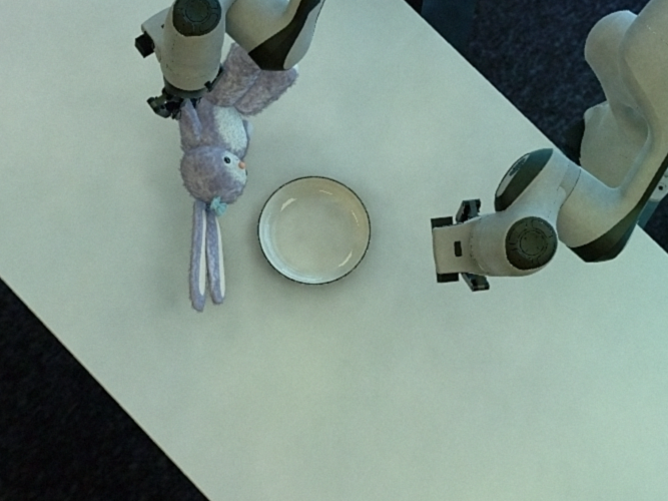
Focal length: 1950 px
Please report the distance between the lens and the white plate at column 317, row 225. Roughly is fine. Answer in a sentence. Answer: The camera is separated from the white plate at column 317, row 225 by 3.1 meters.
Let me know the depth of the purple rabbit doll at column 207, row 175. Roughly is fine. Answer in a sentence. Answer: Judging by eye, the purple rabbit doll at column 207, row 175 is 3.0 meters from the camera.
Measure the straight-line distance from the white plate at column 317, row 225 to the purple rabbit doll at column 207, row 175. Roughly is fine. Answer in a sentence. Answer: The distance separating the white plate at column 317, row 225 and the purple rabbit doll at column 207, row 175 is roughly 0.2 meters.
